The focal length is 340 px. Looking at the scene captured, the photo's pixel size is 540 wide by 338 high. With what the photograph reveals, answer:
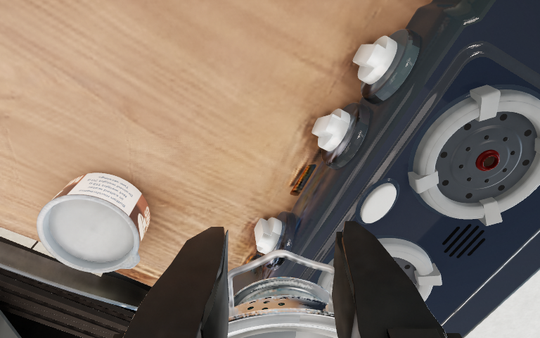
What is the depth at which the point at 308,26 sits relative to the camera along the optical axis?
0.666 ft

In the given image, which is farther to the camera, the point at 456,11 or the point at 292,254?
the point at 456,11

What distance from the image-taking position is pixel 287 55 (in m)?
0.210

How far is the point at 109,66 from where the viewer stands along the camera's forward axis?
21.0cm

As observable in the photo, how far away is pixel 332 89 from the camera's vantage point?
221mm

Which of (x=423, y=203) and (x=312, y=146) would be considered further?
(x=312, y=146)

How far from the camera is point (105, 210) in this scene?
0.229 meters

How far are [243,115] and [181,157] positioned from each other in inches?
2.14

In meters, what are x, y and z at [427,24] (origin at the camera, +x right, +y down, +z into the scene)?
(0.084, -0.077, 0.180)

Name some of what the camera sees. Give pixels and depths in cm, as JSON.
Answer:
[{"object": "silver colander pot", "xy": [306, 292], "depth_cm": 15.7}, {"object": "stove knob", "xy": [382, 51], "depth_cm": 18.3}, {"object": "white stove button", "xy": [378, 202], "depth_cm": 20.4}]

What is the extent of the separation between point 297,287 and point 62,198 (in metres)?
0.161

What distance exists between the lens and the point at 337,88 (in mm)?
220

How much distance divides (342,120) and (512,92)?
8.8 cm

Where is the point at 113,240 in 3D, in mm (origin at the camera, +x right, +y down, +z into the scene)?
(-112, 51, 241)

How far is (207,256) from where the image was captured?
0.304ft

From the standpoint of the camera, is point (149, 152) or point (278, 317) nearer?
point (278, 317)

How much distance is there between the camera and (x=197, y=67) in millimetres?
212

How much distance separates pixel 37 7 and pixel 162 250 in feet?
0.608
